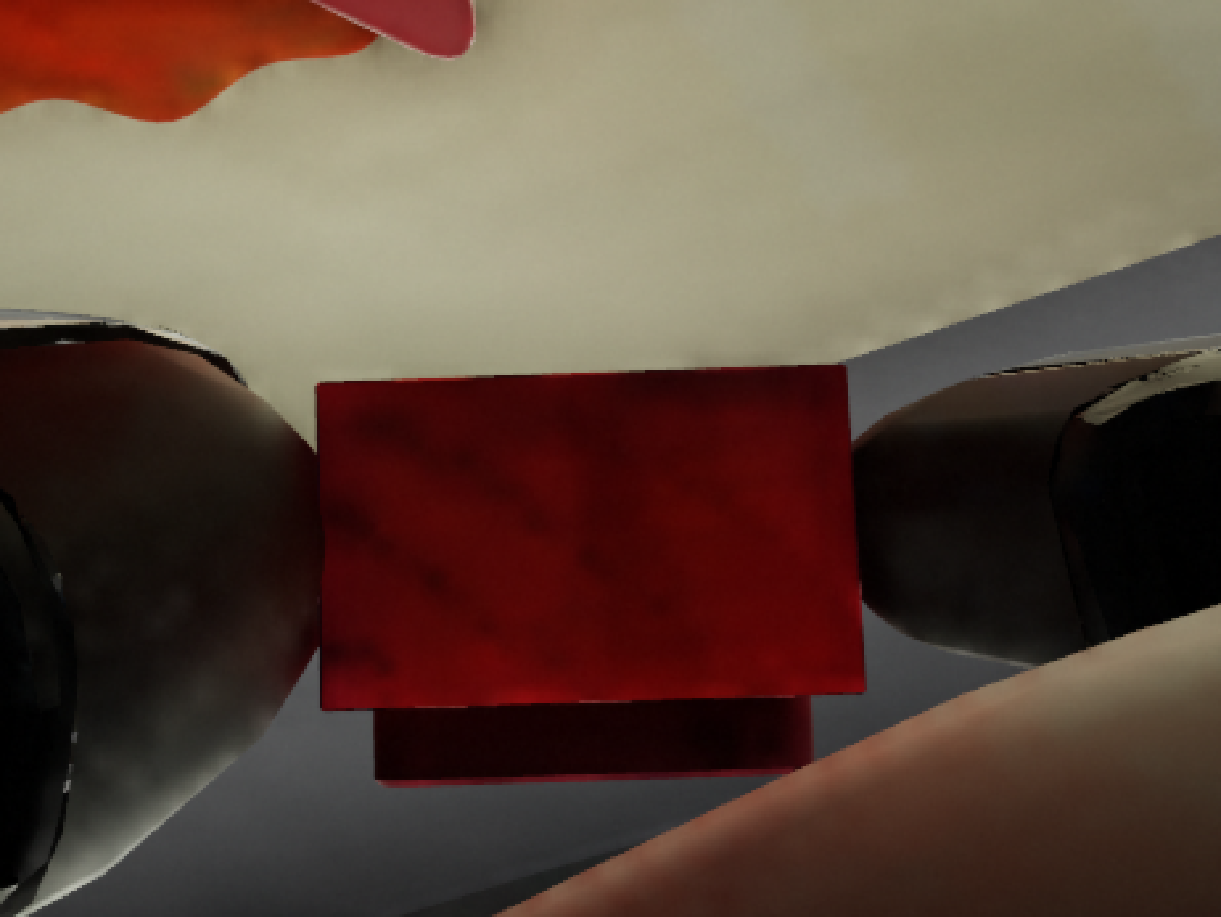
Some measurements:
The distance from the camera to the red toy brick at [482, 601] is 115 mm.
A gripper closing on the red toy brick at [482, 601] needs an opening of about 32 mm.
